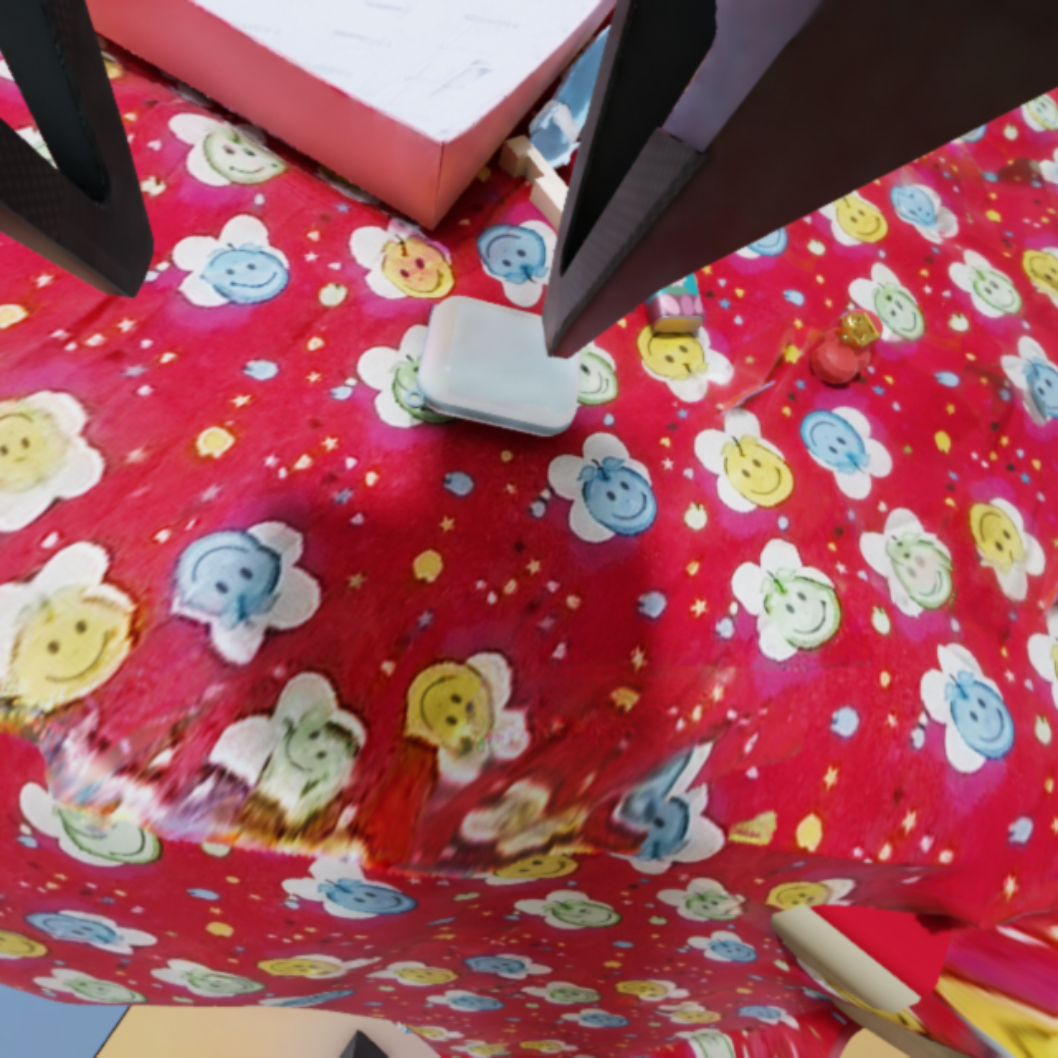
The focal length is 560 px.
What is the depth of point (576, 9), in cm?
28.1
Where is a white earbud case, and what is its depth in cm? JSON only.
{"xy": [506, 377], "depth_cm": 18.1}
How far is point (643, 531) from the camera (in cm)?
19.5
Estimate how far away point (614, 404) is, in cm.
21.5
